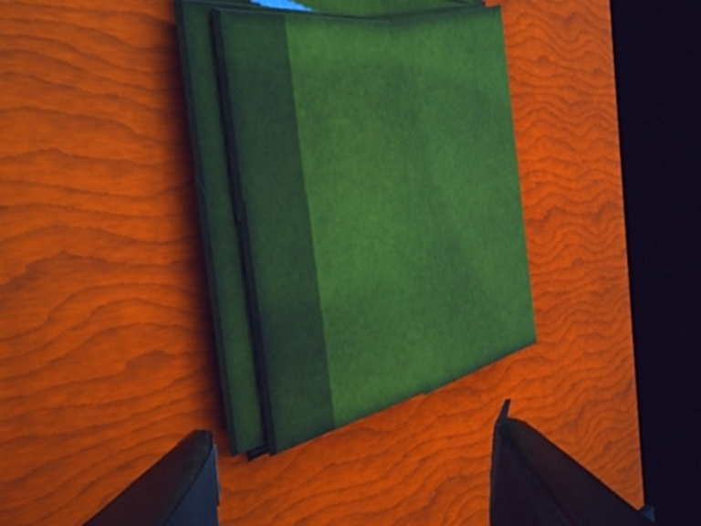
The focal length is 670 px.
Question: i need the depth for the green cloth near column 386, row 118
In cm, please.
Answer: 23.0

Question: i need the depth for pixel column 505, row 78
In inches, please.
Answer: 11.3

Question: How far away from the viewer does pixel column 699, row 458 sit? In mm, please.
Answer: 1503

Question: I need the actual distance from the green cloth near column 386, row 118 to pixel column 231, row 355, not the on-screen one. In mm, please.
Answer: 98

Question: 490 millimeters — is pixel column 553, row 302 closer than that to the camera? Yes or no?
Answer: Yes.

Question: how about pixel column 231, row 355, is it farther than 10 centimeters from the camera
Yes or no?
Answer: Yes.

